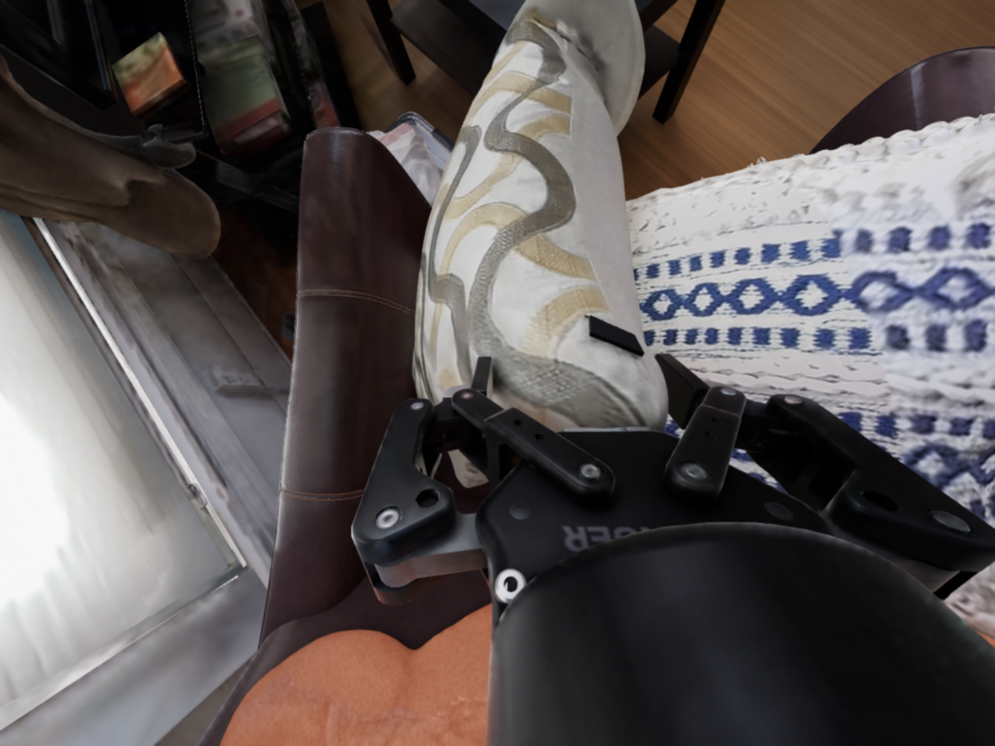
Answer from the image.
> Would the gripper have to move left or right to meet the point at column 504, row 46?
Left!
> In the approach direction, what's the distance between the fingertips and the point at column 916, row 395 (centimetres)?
The point at column 916, row 395: 5.8 centimetres.
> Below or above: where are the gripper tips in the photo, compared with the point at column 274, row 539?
The gripper tips appear above the point at column 274, row 539 in the photo.
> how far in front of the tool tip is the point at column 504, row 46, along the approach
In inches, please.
Something like 11.1 inches.
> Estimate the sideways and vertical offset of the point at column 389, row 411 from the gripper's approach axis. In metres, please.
Move the gripper 0.203 metres left and 0.175 metres down.
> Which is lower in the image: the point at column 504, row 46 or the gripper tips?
The gripper tips are lower in the image.
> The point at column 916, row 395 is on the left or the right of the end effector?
From what I can see, right.
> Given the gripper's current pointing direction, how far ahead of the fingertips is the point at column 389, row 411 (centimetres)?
Something like 18.8 centimetres.
